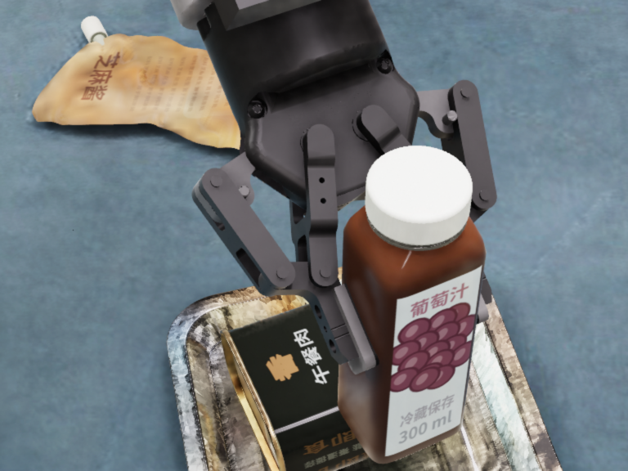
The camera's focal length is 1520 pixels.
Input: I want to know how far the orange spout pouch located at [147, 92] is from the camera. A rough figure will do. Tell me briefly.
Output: The camera is 1.06 m from the orange spout pouch located at [147, 92].
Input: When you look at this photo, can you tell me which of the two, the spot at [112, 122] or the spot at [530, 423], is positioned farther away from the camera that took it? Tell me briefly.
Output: The more distant is the spot at [112, 122].
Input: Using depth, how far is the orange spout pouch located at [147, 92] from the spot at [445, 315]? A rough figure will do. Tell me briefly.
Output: It's about 0.48 m.
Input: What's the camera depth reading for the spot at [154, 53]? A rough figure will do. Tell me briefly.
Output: 1.10 m.
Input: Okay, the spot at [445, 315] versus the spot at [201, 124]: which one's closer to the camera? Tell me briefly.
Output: The spot at [445, 315], by the look of it.
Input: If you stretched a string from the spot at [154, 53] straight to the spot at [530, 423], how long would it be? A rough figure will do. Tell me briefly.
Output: Approximately 0.44 m.
